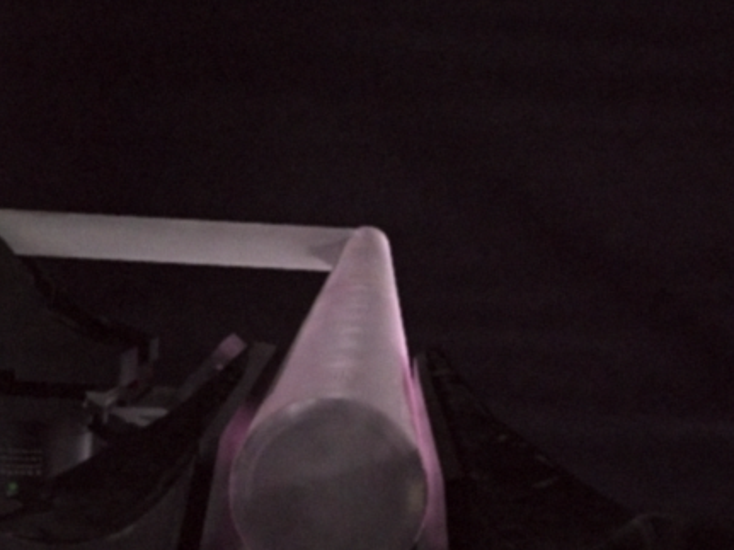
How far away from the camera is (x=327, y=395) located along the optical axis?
0.320 ft

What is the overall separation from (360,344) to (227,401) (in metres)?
0.027

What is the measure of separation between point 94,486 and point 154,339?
35.4 centimetres

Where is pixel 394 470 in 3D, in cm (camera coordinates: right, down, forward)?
(0.3, 2.4, 9.8)

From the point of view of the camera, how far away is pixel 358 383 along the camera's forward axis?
10.5 cm

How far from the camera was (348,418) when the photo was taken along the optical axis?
0.097m

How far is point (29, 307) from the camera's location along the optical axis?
14.66 inches

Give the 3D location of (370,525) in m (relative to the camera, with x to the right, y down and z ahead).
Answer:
(0.000, 0.031, 0.099)

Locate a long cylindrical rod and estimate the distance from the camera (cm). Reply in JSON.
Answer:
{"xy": [365, 460], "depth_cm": 9.8}

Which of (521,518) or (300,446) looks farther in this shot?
(300,446)

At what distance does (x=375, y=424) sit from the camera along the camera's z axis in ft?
0.319

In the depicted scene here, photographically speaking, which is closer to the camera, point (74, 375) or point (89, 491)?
point (89, 491)

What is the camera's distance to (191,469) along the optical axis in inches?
3.60

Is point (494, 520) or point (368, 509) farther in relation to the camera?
point (368, 509)

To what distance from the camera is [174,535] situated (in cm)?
8.5

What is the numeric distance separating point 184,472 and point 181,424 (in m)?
0.014

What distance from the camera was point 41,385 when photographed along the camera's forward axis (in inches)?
16.19
